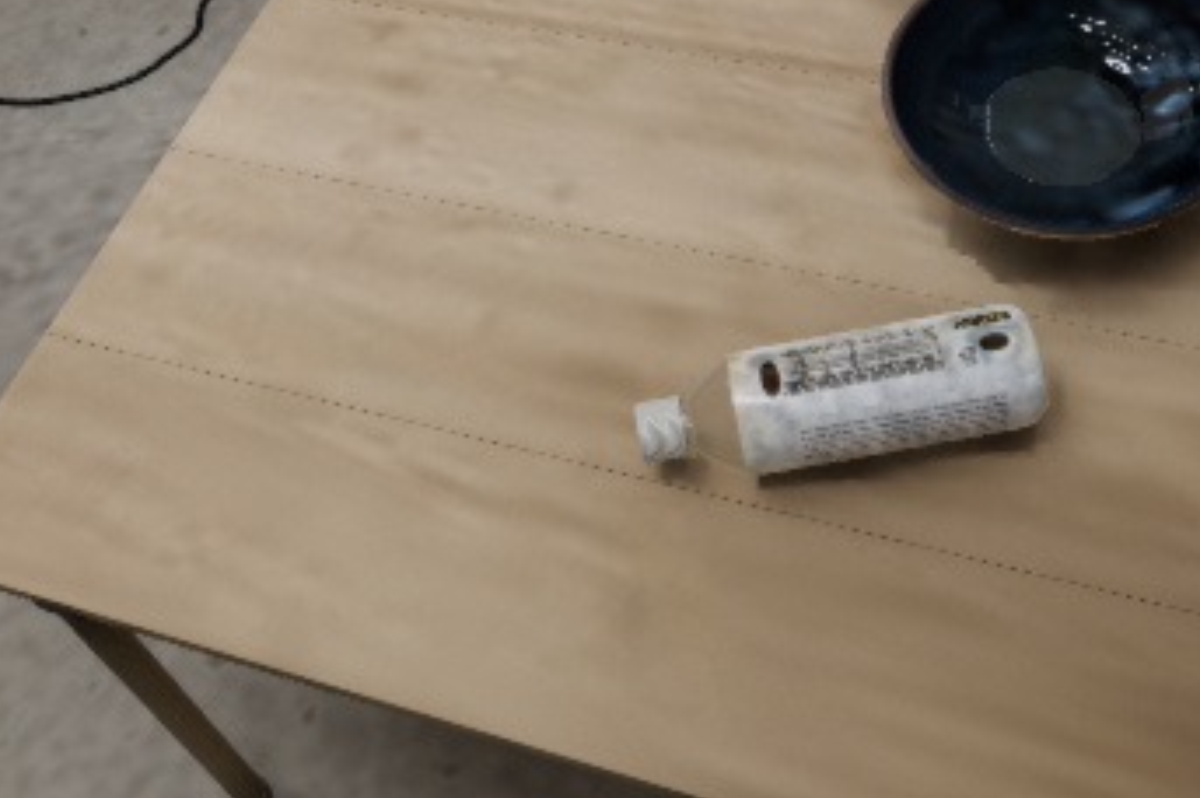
distance camera the dark blue ceramic bowl located at x=1086, y=89
I need it in centimeters. A rough figure will do.

about 92 cm

What's the length of the vector from the white bottle located at x=851, y=372 to the dark blue ceramic bowl located at x=1086, y=89 in centimeters? A rough figure will do.

about 25 cm

what is distance of the white bottle located at x=851, y=372 to the camera
I need it in centimeters. A rough figure will do.

about 80 cm

Would a 10 cm slot accommodate the white bottle located at x=851, y=372 widthwise? (yes/no)

yes

The white bottle located at x=851, y=372 — how long is it in centimeters? A rough figure will do.

about 19 cm

